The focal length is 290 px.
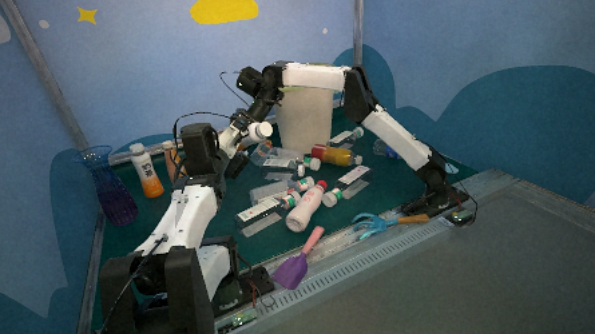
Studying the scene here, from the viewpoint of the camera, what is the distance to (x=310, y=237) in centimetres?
72.6

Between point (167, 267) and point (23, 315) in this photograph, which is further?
point (23, 315)

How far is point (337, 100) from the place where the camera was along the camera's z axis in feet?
4.628

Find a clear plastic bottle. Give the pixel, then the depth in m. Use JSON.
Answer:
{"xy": [254, 225], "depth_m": 0.753}

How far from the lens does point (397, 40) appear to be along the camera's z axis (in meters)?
1.191

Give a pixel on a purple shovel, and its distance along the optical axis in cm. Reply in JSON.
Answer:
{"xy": [286, 274], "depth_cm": 63.7}

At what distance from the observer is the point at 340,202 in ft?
2.845

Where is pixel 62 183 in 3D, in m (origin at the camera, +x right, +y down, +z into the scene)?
(-0.664, 0.048, 0.808)

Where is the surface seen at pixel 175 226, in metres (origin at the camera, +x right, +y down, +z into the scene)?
(-0.151, 0.074, 0.355)

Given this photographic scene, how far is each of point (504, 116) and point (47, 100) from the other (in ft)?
4.673

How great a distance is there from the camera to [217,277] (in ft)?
1.525

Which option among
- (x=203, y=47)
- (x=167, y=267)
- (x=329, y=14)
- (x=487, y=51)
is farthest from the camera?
(x=329, y=14)

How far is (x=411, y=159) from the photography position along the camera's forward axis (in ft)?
2.508

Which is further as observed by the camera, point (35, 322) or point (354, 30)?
point (354, 30)

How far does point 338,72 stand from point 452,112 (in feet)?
1.839

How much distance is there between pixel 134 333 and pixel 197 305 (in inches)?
2.50

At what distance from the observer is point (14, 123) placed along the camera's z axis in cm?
67.3

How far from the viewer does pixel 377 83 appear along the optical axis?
4.473 ft

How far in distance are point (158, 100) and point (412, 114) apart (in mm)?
1019

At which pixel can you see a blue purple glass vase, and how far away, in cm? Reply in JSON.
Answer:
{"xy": [118, 195], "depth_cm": 80.4}
